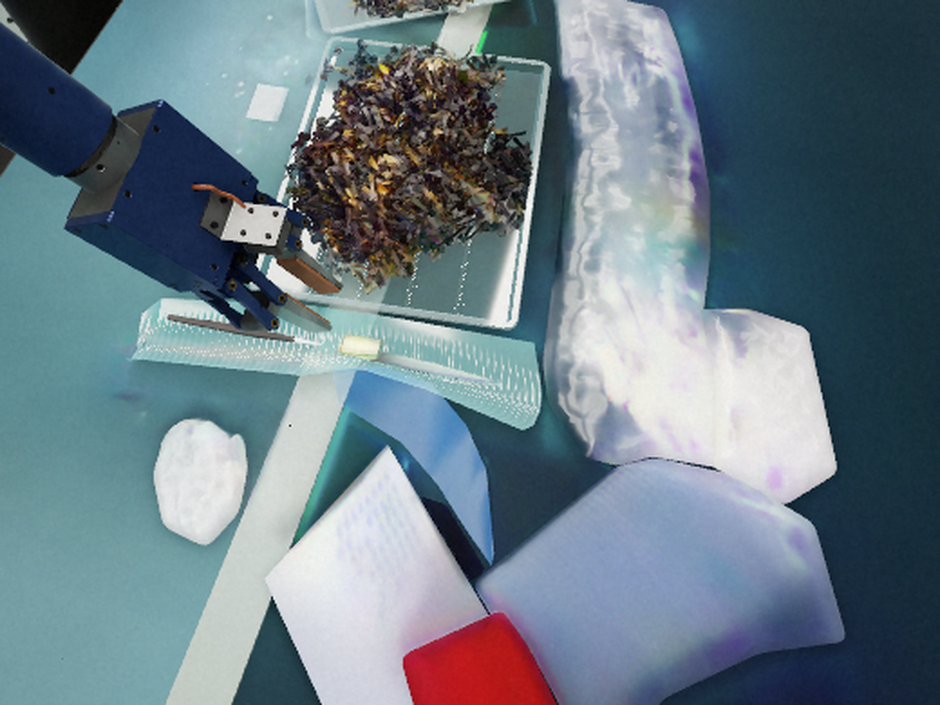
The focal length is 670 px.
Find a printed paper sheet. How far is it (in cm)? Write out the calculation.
Position in the image: (335, 590)
Opposite edges: (296, 647), (452, 555)
Span in the image = sqrt((452 - 296)**2 + (647 - 555)**2) = 181 px
Real span ~ 13.3 cm
Depth = focal length * real span / span in the image = 670 * 13.3 / 181 = 49.2 cm
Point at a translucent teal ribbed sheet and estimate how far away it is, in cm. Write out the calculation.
Position in the image: (436, 342)
Opposite edges: (141, 318), (540, 388)
Span in the image = sqrt((540 - 141)**2 + (388 - 318)**2) = 405 px
Real span ~ 36.4 cm
Depth = focal length * real span / span in the image = 670 * 36.4 / 405 = 60.2 cm
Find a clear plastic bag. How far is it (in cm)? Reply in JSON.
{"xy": [658, 333], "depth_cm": 60.8}
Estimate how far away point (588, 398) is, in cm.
58.3
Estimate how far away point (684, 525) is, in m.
0.547
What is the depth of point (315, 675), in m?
0.492
